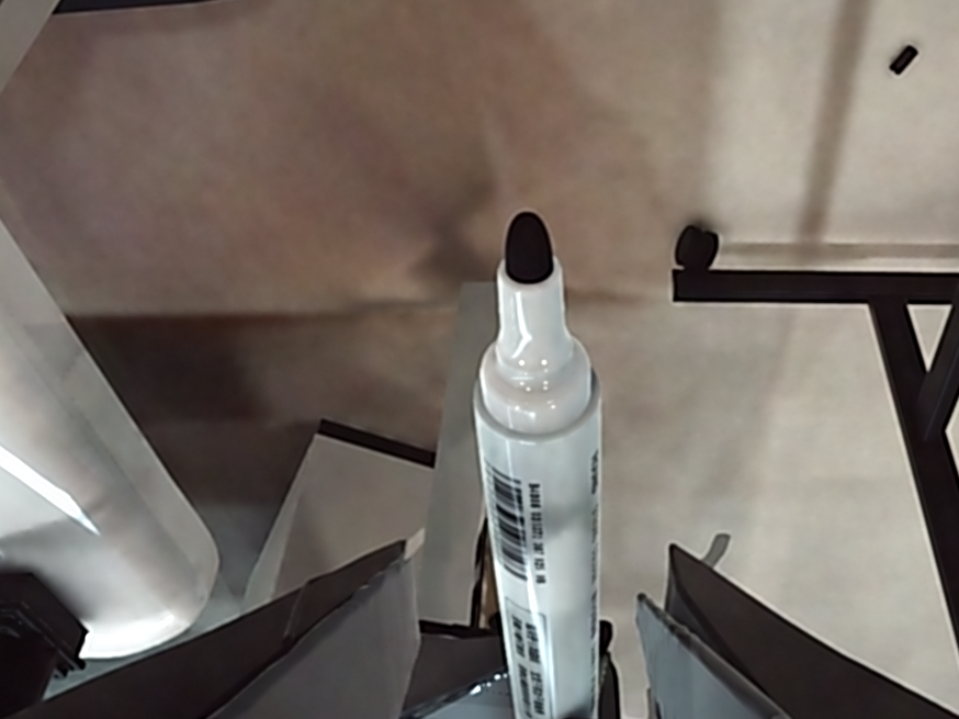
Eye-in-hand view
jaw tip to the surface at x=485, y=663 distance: 2.7 in
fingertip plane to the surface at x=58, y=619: 9.8 in
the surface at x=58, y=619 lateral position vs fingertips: 9.5 in to the left
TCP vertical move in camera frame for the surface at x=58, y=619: down
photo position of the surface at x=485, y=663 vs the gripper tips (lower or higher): lower
